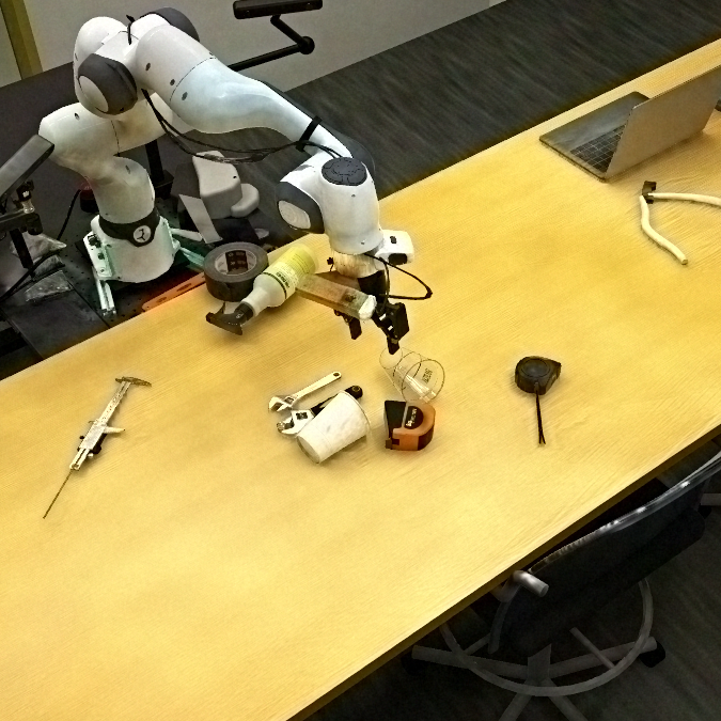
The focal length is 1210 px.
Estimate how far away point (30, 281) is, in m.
2.535
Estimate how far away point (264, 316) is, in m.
2.320
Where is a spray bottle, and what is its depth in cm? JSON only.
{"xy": [295, 267], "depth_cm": 232.7}
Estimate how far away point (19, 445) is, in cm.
209.0
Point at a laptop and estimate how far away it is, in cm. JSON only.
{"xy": [636, 124], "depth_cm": 248.8}
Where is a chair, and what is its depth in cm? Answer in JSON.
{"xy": [507, 610], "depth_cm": 206.0}
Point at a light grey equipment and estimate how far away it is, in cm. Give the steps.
Location: (204, 183)
Edge pixels: (172, 201), (259, 201)
Size in the image = 259 − 172 = 87 px
Real size ≈ 19.4 cm
Distance from the camera = focal length × real size / size in the image = 1210 × 19.4 / 87 = 269.8 cm
